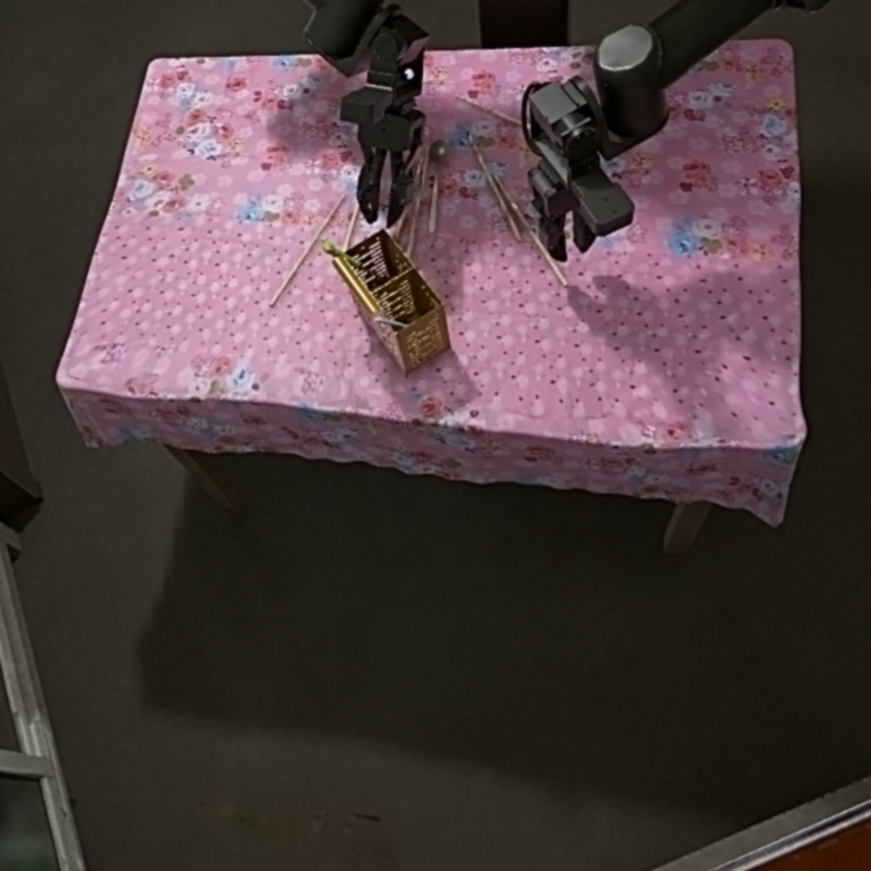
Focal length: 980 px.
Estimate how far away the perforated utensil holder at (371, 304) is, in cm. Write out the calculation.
True size ~ 19.6 cm
Edges: (355, 244), (437, 356)
Apparent size = sqrt((437 - 355)**2 + (356 - 244)**2) = 139 px
Depth = focal length * true size / apparent size = 980 * 19.6 / 139 = 138.2 cm
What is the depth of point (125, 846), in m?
1.921
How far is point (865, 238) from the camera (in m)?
2.117
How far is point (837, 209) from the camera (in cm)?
215.8
